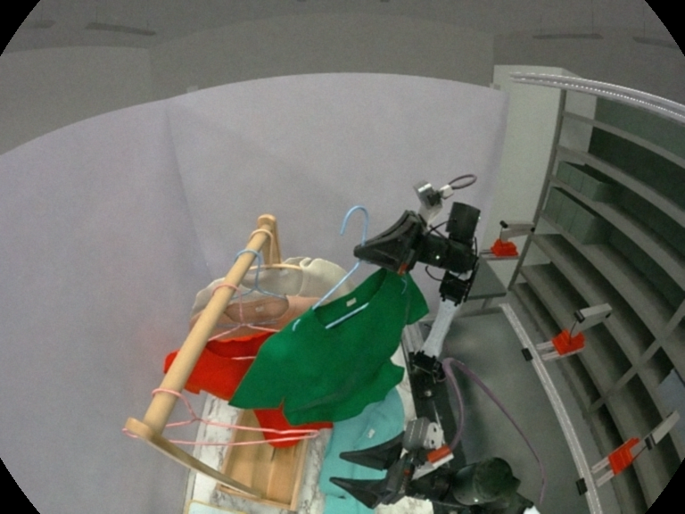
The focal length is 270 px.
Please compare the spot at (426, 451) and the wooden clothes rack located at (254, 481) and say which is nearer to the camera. The spot at (426, 451).
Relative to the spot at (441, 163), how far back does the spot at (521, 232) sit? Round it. 0.65 m.
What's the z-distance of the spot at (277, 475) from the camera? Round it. 0.61 m.
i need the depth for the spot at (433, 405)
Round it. 0.80 m.
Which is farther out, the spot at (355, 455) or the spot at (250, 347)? The spot at (250, 347).
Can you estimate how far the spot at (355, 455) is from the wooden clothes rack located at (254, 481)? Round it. 0.52 m.
